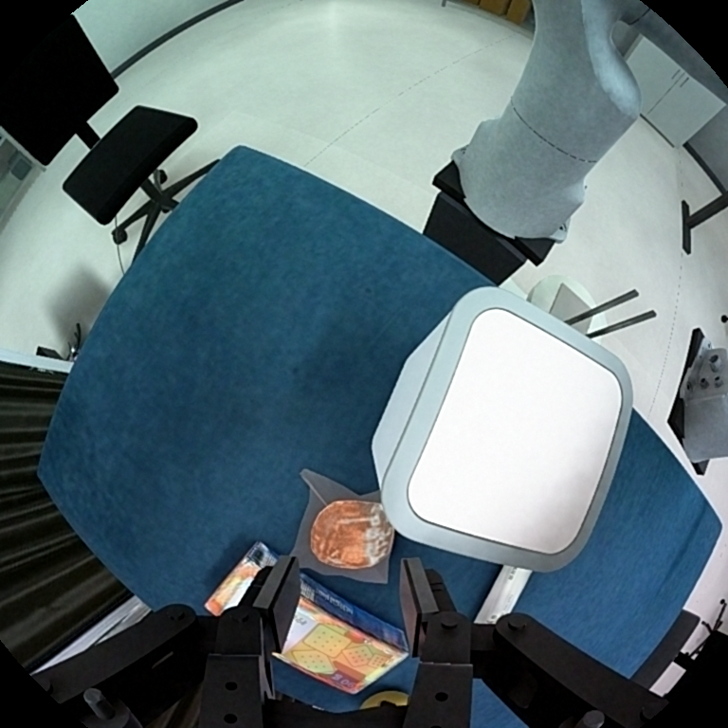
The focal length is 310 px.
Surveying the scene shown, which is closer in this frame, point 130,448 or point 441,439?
point 441,439

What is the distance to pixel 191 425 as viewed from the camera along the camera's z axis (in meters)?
0.30

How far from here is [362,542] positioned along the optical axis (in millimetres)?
266

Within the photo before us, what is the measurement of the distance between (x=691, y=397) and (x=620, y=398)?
0.39 meters

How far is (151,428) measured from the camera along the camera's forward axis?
11.77 inches

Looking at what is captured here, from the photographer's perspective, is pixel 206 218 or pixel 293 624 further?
pixel 206 218

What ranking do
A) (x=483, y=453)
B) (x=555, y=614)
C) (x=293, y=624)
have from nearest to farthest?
(x=483, y=453) < (x=293, y=624) < (x=555, y=614)

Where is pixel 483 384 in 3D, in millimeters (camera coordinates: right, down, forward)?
(60, 10, 149)

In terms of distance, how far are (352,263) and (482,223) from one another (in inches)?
6.87

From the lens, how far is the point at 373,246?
0.34 metres

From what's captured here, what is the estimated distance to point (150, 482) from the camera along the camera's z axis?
29.0 cm

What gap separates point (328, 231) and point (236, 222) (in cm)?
11.7

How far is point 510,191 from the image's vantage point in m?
0.28

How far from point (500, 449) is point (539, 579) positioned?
0.31 meters

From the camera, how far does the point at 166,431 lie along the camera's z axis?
0.30 m

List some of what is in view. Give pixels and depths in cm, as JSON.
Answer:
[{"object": "brown bread", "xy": [362, 536], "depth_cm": 26.8}, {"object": "white bin", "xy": [472, 420], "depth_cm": 14.6}]

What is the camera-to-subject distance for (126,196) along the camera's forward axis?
2.130ft

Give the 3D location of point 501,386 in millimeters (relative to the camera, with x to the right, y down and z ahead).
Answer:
(70, 11, 149)
